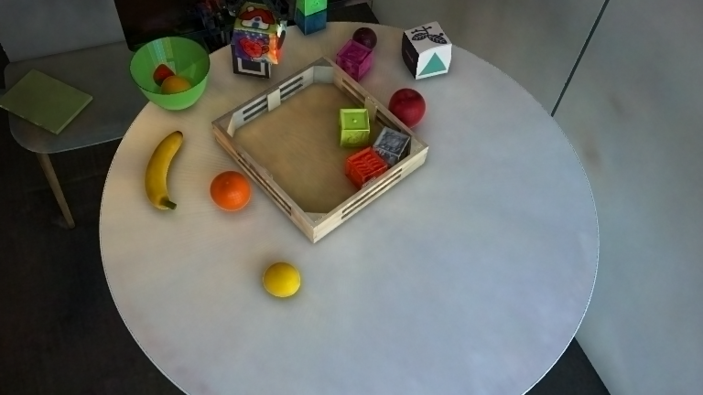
The range from the camera to the yellow banana at (x=152, y=178) is 1.2 m.
The distance from the camera to the dark blue block at (x=319, y=21) is 1.4 m.
The actual distance between the green rectangular slab at (x=33, y=91) and the dark blue block at (x=319, y=21) is close to 1.2 m.
